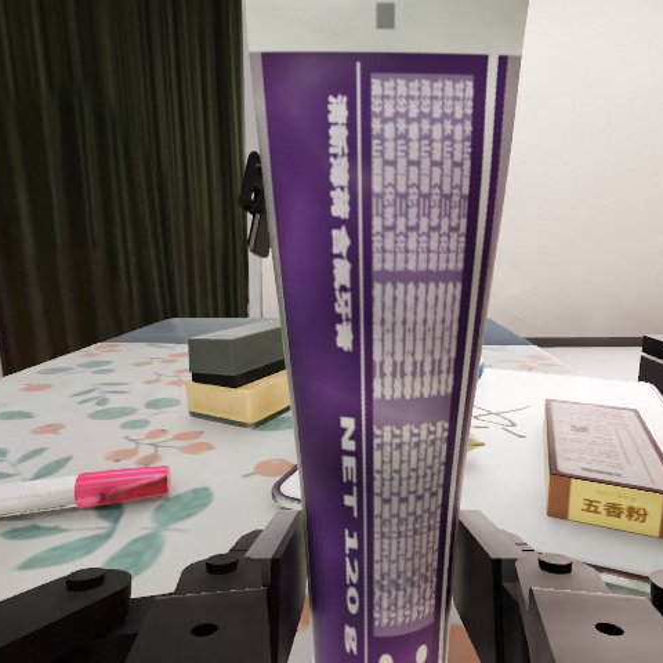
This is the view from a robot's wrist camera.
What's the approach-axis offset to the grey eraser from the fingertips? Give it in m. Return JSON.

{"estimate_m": 0.216}

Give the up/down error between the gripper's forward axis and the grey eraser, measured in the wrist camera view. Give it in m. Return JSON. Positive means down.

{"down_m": -0.058}

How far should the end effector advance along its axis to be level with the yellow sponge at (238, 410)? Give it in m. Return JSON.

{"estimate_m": 0.229}

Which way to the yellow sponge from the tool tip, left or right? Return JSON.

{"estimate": "left"}

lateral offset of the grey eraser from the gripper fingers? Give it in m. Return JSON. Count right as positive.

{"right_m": -0.098}

